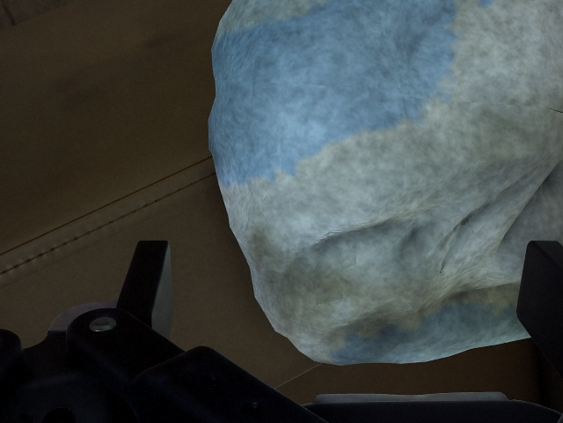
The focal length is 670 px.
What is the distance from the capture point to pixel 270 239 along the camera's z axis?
0.19m

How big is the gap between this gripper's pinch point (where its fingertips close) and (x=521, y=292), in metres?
0.05

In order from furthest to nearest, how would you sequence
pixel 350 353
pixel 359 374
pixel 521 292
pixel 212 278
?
1. pixel 359 374
2. pixel 212 278
3. pixel 350 353
4. pixel 521 292

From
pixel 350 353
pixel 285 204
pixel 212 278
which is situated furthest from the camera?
pixel 212 278

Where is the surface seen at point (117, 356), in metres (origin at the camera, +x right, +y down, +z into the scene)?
(-0.025, 0.022, 0.103)

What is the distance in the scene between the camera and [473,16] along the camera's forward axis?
0.566 ft

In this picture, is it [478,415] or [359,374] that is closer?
[478,415]

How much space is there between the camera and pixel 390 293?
0.19 m

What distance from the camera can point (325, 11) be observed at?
17.4 cm

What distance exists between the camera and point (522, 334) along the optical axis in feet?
0.74

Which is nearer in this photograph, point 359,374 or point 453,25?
point 453,25

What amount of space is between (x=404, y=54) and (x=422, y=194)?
0.04 m

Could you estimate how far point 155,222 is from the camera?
8.92 inches

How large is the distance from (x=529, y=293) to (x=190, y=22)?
0.32 meters

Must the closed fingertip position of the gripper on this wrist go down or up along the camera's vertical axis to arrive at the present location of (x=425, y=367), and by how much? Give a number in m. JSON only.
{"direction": "down", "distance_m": 0.133}

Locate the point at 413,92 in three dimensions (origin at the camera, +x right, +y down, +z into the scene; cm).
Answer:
(3.4, -3.1, 17.3)

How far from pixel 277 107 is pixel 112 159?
101 millimetres

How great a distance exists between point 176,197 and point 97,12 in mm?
436

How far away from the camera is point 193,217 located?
0.23m

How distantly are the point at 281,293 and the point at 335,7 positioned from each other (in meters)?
0.09

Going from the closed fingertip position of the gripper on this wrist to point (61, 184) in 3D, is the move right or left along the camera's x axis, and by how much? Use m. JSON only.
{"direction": "left", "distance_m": 0.098}

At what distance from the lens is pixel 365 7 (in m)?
0.17

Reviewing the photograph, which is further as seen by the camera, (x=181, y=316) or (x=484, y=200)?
(x=181, y=316)

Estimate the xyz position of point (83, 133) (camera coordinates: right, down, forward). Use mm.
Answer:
(-89, -35, 298)

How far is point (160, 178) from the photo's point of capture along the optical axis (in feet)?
0.76

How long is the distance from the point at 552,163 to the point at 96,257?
0.14m

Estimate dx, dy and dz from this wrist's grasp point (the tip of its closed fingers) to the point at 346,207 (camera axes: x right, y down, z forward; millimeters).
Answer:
(2, -12, 3)
